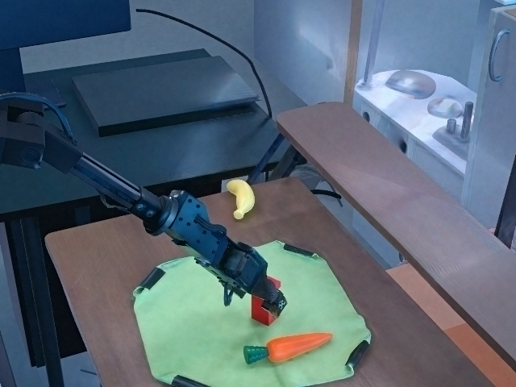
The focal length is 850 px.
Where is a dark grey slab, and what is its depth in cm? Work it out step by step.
Location: (106, 108)
Edge pixels: (83, 107), (246, 83)
Span in the image = √((246 − 83)² + (107 − 83)²) = 165 px
Physical span ≈ 36.8 cm
Distance = focal length × physical span / span in the image = 850 × 36.8 / 165 = 189.6 cm
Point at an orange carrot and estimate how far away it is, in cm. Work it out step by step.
Location: (297, 346)
Edge pixels: (286, 336), (291, 357)
Span in the image = √((291 − 286)² + (357 − 336)²) = 22 px
Physical span ≈ 2.8 cm
Distance = focal length × physical span / span in the image = 850 × 2.8 / 22 = 108.2 cm
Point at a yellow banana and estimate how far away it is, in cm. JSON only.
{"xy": [241, 193], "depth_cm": 137.4}
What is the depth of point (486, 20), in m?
2.247
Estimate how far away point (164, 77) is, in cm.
194.6
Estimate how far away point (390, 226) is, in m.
1.120
